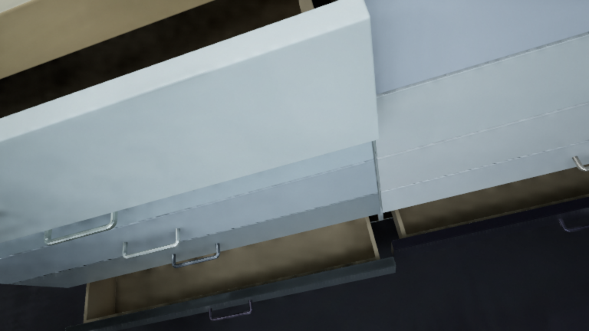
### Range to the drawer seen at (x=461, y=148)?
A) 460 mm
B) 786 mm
A

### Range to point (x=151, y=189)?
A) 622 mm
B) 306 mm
B

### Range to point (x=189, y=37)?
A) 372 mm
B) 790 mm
A

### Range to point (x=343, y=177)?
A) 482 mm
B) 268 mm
A

